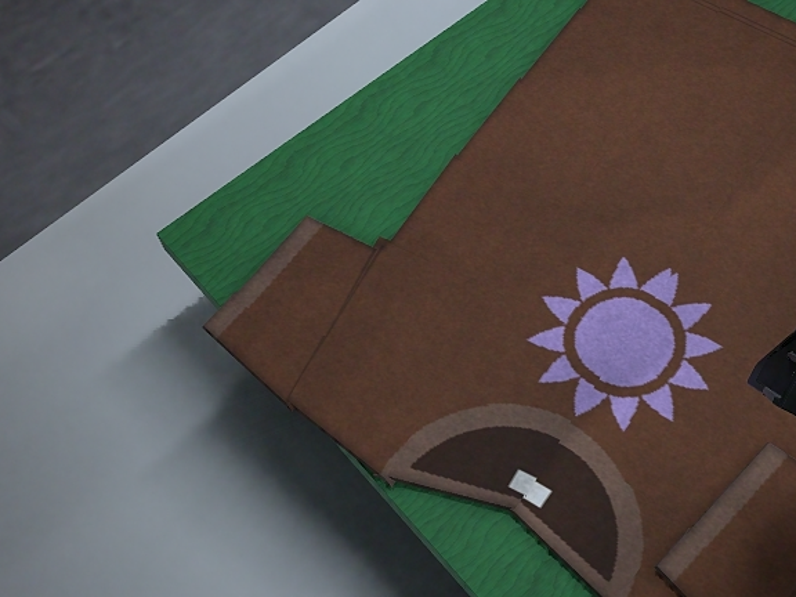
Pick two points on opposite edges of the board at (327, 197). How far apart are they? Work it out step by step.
Physical size ≈ 29.0 cm
Opposite edges: (199, 288), (553, 38)
Apparent size = √((553 − 199)² + (288 − 38)²) = 433 px
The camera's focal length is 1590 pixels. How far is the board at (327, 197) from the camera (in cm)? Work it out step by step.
Distance from the camera = focal length × physical size ÷ apparent size = 1590 × 29.0 ÷ 433 = 106.5 cm
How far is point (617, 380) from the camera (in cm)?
94.4
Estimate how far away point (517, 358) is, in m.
0.955
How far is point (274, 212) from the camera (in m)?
1.022
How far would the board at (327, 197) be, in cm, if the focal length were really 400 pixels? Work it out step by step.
Distance from the camera = focal length × physical size ÷ apparent size = 400 × 29.0 ÷ 433 = 26.8 cm
